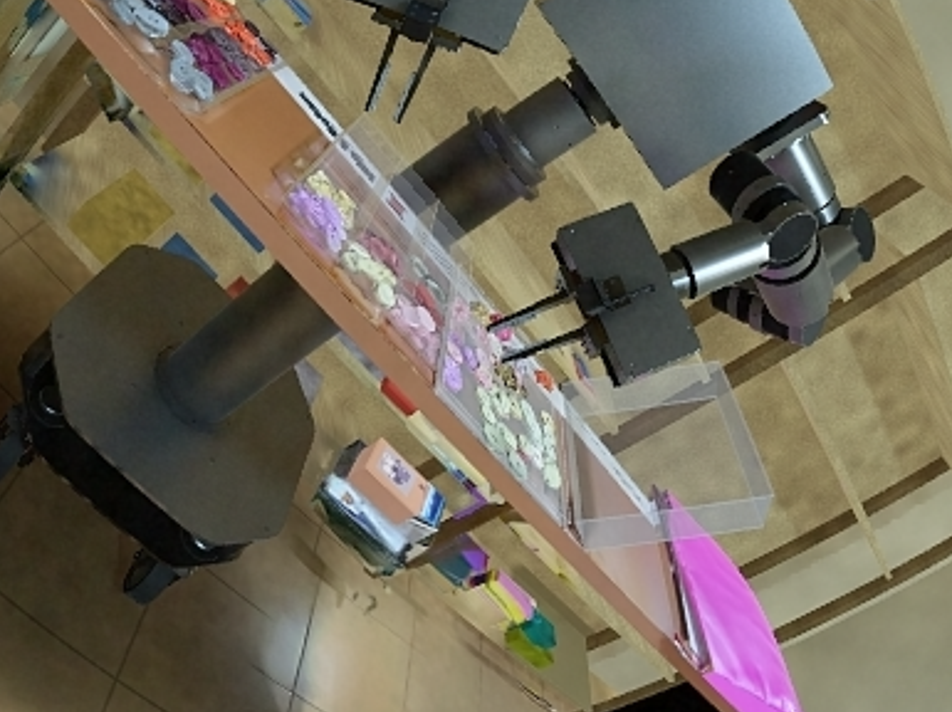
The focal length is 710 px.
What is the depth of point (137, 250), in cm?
129.1
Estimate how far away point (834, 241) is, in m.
0.929
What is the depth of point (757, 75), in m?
0.867
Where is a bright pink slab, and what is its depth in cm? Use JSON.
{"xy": [755, 668], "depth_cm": 79.0}
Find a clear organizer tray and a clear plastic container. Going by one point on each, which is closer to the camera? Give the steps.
Clear organizer tray: pixel (362, 181), depth ≈ 58.2 cm
Clear plastic container: pixel (666, 426), depth ≈ 79.2 cm
Depths: 58.2 < 79.2
Closer: clear organizer tray
